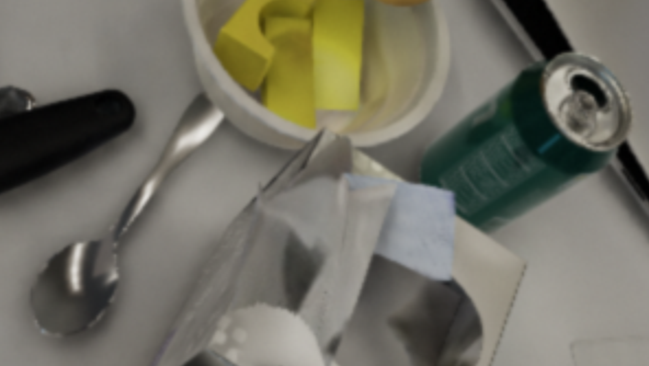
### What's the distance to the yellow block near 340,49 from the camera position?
59.1 cm

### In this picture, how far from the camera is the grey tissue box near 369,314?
46.7 cm

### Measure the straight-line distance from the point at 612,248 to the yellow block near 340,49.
21.5 cm

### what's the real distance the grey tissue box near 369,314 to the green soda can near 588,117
15.1 cm

